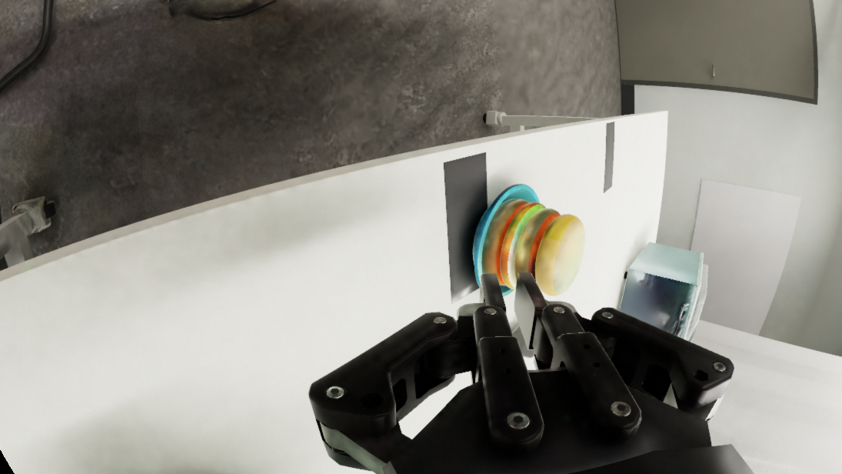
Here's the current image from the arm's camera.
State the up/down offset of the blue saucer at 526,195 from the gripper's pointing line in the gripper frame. Should be 2.4 cm up.
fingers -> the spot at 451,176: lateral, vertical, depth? 2.6 cm to the left, 4.6 cm up and 7.6 cm forward, relative to the hand.
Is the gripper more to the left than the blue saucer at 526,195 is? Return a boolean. True
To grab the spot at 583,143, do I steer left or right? Pretty sure it's right.
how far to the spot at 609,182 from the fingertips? 43.6 cm.
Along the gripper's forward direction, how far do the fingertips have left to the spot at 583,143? Around 26.2 cm forward.
